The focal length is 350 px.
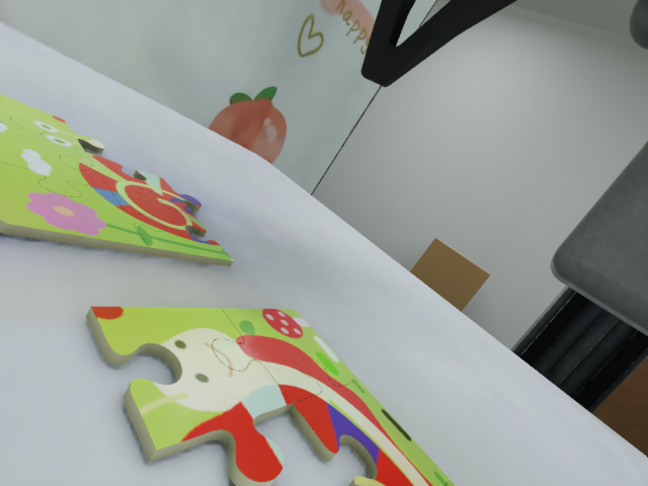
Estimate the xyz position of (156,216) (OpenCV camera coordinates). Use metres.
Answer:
(-0.052, -0.008, 0.110)

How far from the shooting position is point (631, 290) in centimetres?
31.1

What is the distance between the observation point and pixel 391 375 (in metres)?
0.117

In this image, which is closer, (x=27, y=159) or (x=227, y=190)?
(x=27, y=159)

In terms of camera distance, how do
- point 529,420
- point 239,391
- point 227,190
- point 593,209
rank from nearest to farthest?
point 239,391
point 529,420
point 227,190
point 593,209

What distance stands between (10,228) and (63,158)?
48 millimetres

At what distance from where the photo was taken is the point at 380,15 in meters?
0.149

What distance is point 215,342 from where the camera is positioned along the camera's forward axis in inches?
2.86

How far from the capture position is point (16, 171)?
0.279 ft

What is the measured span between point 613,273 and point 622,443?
0.148 metres

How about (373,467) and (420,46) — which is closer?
(373,467)

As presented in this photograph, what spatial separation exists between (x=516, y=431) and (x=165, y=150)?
218 millimetres

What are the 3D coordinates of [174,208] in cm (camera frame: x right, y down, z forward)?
(-5.2, -1.2, 12.4)

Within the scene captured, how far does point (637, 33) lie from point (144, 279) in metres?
0.566

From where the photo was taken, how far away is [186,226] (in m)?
0.118

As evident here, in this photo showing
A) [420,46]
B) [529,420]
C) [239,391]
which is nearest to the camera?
[239,391]

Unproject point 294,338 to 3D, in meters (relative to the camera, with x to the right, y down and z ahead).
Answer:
(-0.008, 0.025, 0.093)

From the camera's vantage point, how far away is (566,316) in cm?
42.6

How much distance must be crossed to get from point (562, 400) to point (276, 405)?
10.22 inches

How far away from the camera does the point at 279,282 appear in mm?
130

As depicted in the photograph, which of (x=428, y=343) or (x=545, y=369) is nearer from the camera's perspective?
(x=428, y=343)

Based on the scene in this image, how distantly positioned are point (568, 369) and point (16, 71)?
0.551 m

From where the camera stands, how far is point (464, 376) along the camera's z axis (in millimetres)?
162
